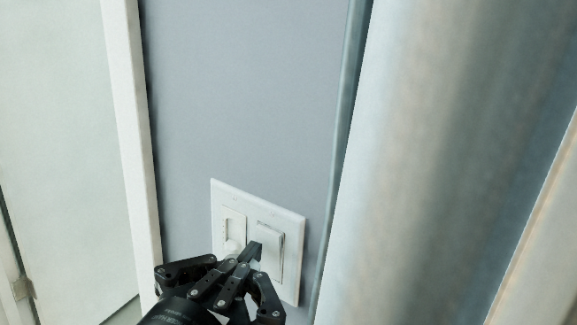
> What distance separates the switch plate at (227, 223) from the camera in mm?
506
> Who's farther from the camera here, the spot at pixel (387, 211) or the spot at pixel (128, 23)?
spot at pixel (128, 23)
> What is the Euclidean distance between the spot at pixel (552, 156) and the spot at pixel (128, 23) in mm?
387
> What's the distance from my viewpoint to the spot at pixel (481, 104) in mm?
205
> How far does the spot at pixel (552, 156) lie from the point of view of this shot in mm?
204
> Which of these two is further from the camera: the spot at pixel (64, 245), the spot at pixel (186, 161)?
spot at pixel (64, 245)
